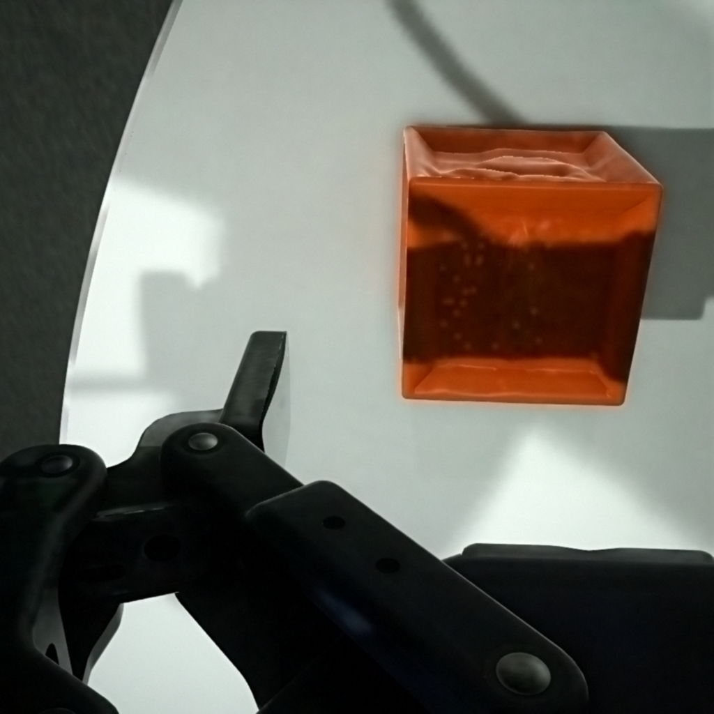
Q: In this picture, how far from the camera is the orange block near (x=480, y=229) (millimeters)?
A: The distance from the camera to the orange block near (x=480, y=229) is 187 mm.
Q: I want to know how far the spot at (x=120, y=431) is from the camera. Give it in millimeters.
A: In camera coordinates, the spot at (x=120, y=431) has a depth of 273 mm.
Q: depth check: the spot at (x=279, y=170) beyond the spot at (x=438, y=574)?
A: Yes.
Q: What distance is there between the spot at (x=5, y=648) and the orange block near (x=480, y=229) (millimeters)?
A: Straight-line distance, the spot at (x=5, y=648) to the orange block near (x=480, y=229): 133 mm.
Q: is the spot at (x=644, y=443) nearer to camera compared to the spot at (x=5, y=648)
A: No.
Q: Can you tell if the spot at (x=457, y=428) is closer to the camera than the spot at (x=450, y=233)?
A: No.
